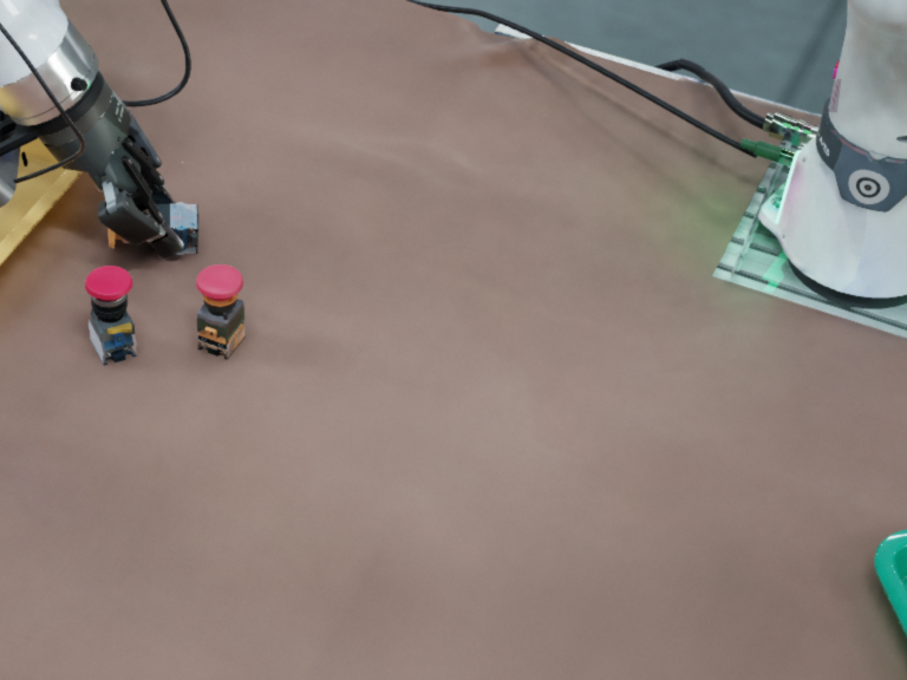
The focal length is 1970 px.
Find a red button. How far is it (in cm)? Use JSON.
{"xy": [221, 316], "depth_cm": 162.3}
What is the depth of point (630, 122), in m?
1.90
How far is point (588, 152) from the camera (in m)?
1.86
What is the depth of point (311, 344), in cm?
166.2
